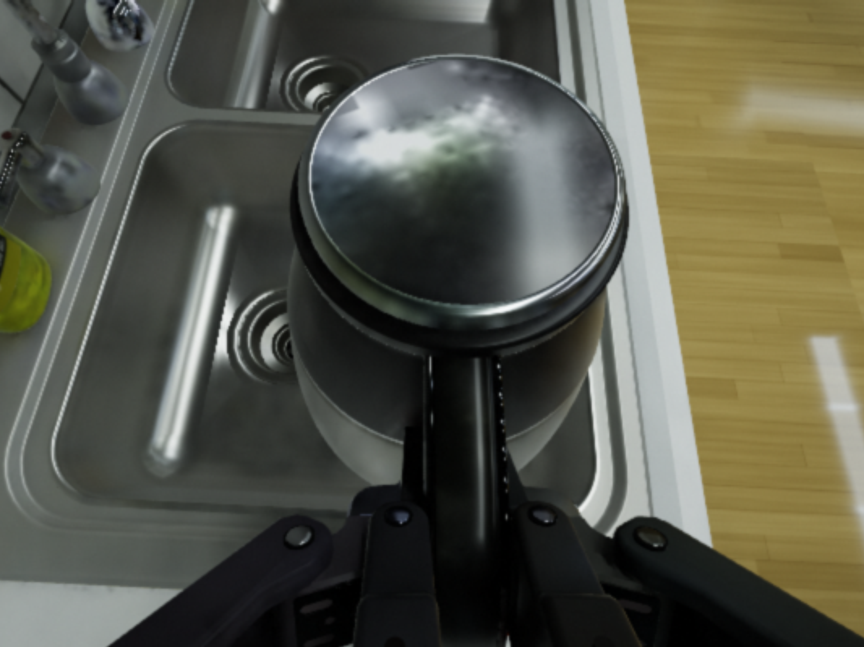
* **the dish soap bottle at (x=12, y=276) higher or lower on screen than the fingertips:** Higher.
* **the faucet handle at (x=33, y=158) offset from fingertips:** Left 32.1 centimetres, up 11.1 centimetres, forward 25.6 centimetres.
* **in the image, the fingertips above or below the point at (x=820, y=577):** Above.
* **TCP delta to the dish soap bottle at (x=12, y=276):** Left 31.2 centimetres, up 2.3 centimetres, forward 20.4 centimetres.
